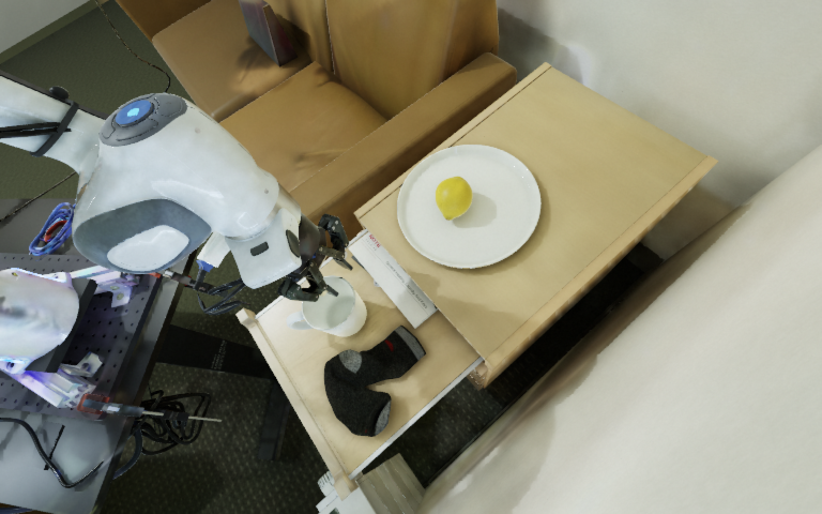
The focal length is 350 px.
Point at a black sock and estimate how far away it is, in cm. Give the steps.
Pixel: (395, 351)
Endpoints: (335, 415), (414, 336)
Span in pixels = √((414 − 335)² + (415 − 336)²) = 112 px
True span ≈ 18.8 cm
Depth = focal length × true span ÷ span in pixels = 350 × 18.8 ÷ 112 = 58.8 cm
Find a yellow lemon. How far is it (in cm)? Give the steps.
Pixel: (451, 196)
Endpoints: (445, 178), (462, 213)
Span in pixels = √((462 − 445)² + (213 − 178)²) = 39 px
True span ≈ 6.9 cm
Depth = focal length × true span ÷ span in pixels = 350 × 6.9 ÷ 39 = 61.9 cm
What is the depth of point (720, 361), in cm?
22.4
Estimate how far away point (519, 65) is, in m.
1.11
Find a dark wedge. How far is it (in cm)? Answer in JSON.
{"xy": [254, 16], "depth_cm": 129.6}
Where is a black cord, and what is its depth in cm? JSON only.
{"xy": [35, 438], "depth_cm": 59.8}
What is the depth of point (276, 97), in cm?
131.0
